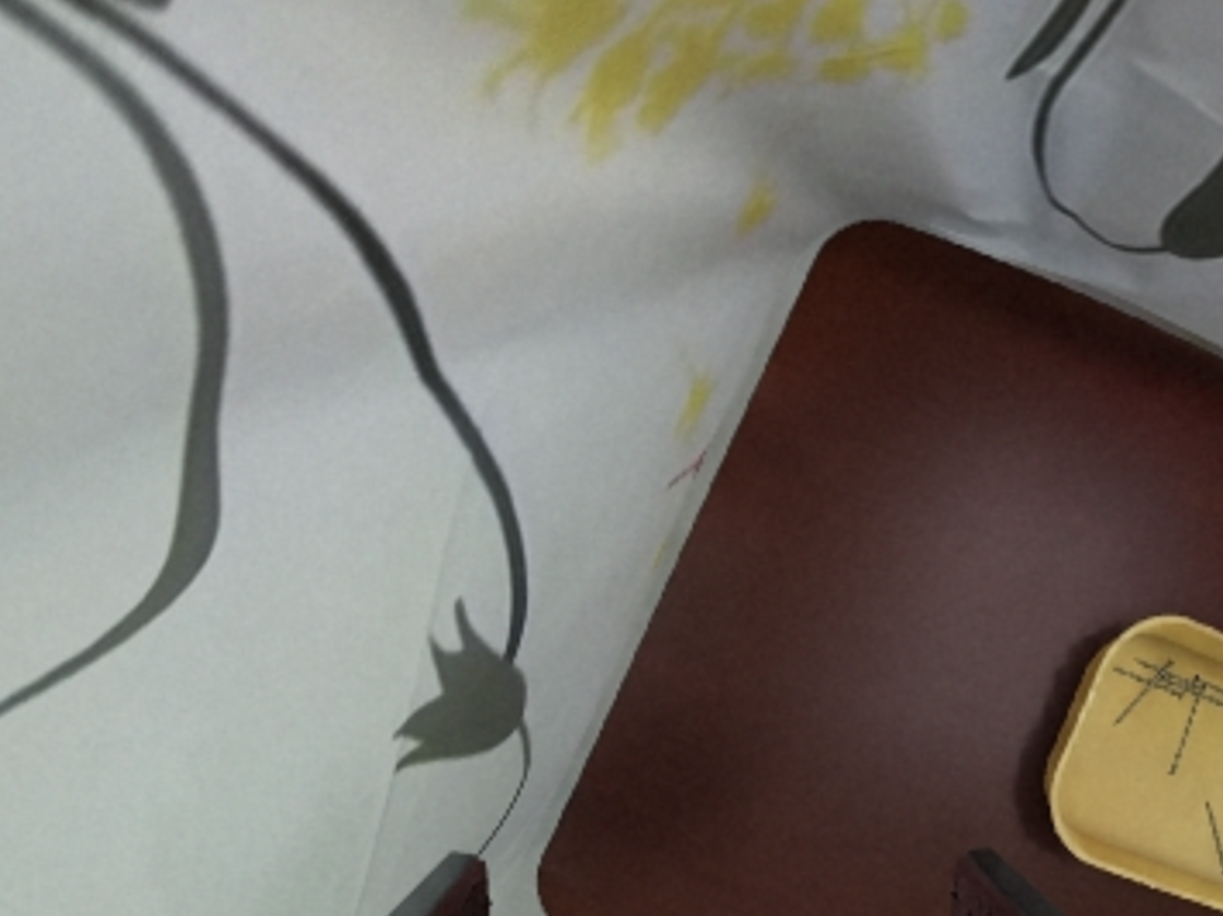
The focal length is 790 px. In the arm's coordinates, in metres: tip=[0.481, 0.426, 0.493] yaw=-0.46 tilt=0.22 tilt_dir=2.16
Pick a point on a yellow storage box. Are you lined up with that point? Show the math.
Yellow storage box: at (1097, 779)
Going straight down, the gripper lands at: (821, 717)
Error right in the picture: about 0.193 m
Error up in the picture: about -0.053 m
Picture right, in the arm's axes = (cos(yaw), sin(yaw)) = (cos(-0.46), sin(-0.46)) = (0.896, -0.444)
Picture up, in the arm's axes = (-sin(yaw), cos(yaw)) = (0.444, 0.896)
Move = error right * picture right + error up * picture up = 0.193 * (0.896, -0.444) + (-0.053) * (0.444, 0.896) = (0.149, -0.133) m
Target = tip + move = (0.481, 0.426) + (0.149, -0.133) = (0.630, 0.293) m
Length of the move = sqrt(0.149^2 + (-0.133)^2) = 0.200 m
Lined up (within 0.02 m)? 0.200 >= 0.02, so no
